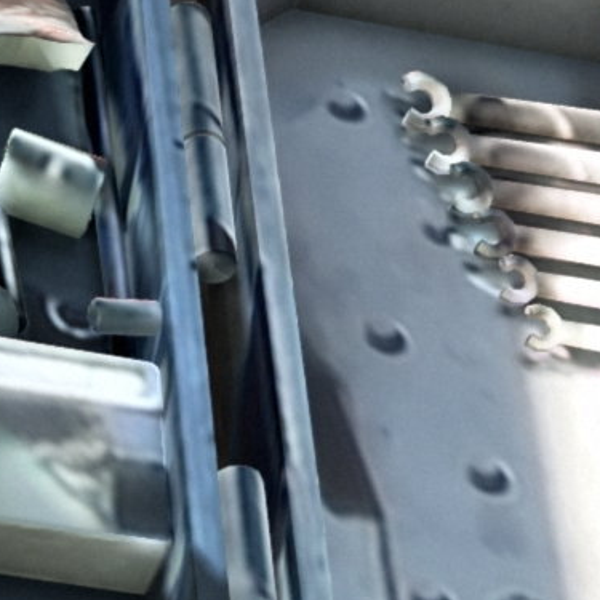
<question>From this vantage point, how far off is pixel (452, 117) in centimeters? Tell me briefly.</question>
<answer>Measured from the camera, pixel (452, 117) is 110.0 cm away.</answer>
<question>distance from camera to pixel (528, 357) in centimeters? Tell me briefly.</question>
<answer>The distance from the camera to pixel (528, 357) is 104.1 cm.</answer>
<question>Let me know whether pixel (66, 316) is farther from the camera than 200 cm. Return a boolean.</question>
<answer>false</answer>
<question>How far apart are pixel (556, 266) and pixel (410, 260) in real space, point to point in centimeters? Tell me briefly.</question>
<answer>The straight-line distance between pixel (556, 266) and pixel (410, 260) is 5.4 cm.</answer>
<question>How far does pixel (528, 357) sit from pixel (452, 117) in centimeters? Tell me briefly.</question>
<answer>From pixel (452, 117) to pixel (528, 357) it is 10.3 cm.</answer>
<question>How far away does pixel (356, 364) sit from the point where this was shot in centimeters? Tell me briefly.</question>
<answer>From the lens, pixel (356, 364) is about 101.1 cm away.</answer>
<question>Looking at this photo, what's the depth of pixel (82, 207) in centimeters? Tell me briefly.</question>
<answer>The depth of pixel (82, 207) is 97.3 cm.</answer>
